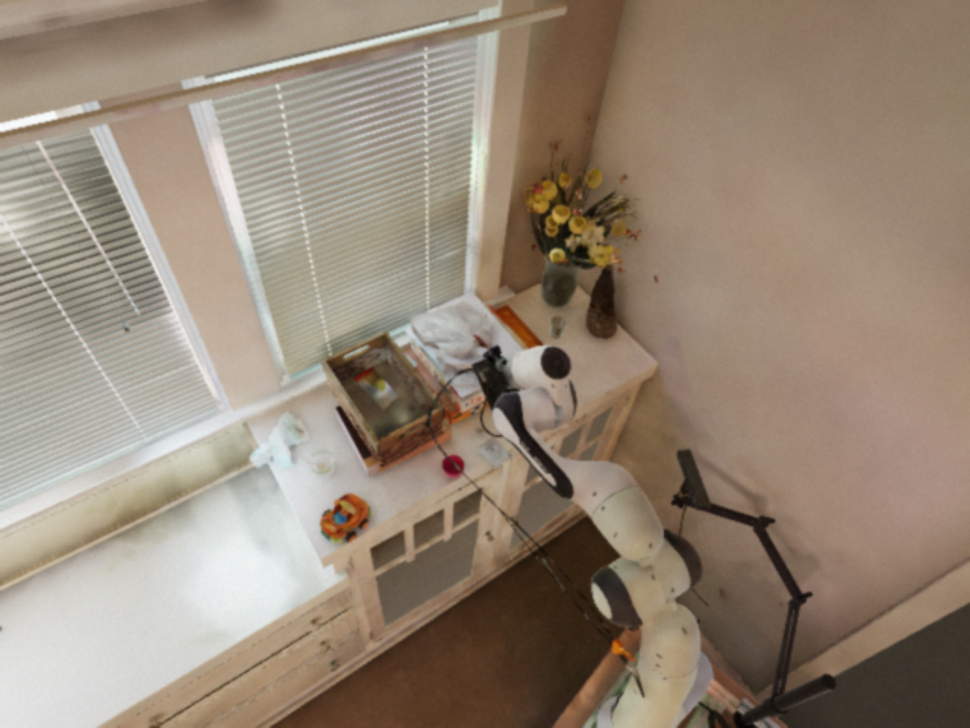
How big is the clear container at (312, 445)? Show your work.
Physical size ≈ 11.0 cm
Edge pixels: (306, 435), (334, 467)
Size in the image = √((334 − 306)² + (467 − 435)²) = 43 px
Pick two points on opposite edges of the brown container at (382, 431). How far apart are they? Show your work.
Physical size ≈ 32.4 cm
Edge pixels: (353, 345), (418, 447)
Size in the image = √((418 − 353)² + (447 − 345)²) = 121 px
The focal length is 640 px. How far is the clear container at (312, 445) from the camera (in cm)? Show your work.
Depth = focal length × physical size ÷ size in the image = 640 × 11.0 ÷ 43 = 163.7 cm
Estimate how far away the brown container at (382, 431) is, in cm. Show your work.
Depth = focal length × physical size ÷ size in the image = 640 × 32.4 ÷ 121 = 171.4 cm
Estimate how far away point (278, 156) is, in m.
1.257
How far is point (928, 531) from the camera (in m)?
1.416
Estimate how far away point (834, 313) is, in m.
1.386
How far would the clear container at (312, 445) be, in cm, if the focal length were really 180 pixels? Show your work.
Depth = focal length × physical size ÷ size in the image = 180 × 11.0 ÷ 43 = 46.0 cm
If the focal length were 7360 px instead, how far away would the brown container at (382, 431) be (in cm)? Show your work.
Depth = focal length × physical size ÷ size in the image = 7360 × 32.4 ÷ 121 = 1970.8 cm
